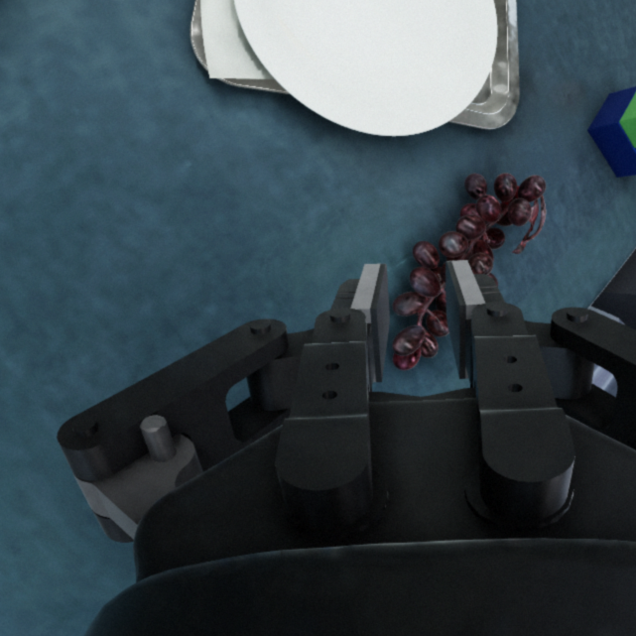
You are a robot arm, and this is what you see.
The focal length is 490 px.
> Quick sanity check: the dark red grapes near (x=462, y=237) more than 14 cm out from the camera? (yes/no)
Yes
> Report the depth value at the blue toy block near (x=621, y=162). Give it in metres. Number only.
0.389
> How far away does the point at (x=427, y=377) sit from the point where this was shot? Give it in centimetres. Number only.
36.1
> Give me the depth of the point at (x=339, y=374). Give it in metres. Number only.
0.086
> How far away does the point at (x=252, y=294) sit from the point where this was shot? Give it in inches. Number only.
12.1
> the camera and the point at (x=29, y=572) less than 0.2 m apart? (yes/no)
No
